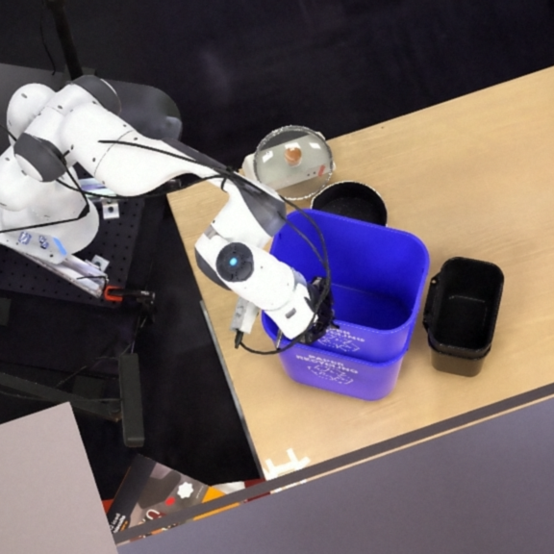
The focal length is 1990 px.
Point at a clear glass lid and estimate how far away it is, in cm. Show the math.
Location: (305, 162)
Edges: (261, 140), (327, 182)
Size in the image = √((327 - 261)² + (182 - 140)²) = 78 px
Actual size ≈ 16.9 cm
Depth = focal length · actual size / size in the image = 1990 · 16.9 / 78 = 431.2 cm
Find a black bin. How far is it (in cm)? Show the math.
Location: (473, 294)
Edges: (452, 353), (471, 258)
Size in the image = √((471 - 452)² + (353 - 258)²) = 97 px
Actual size ≈ 20.0 cm
Depth = focal length · actual size / size in the image = 1990 · 20.0 / 97 = 410.3 cm
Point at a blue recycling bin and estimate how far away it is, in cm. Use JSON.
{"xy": [309, 362], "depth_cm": 390.8}
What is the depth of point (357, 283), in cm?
389.5
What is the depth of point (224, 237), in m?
3.387
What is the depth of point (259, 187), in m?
3.398
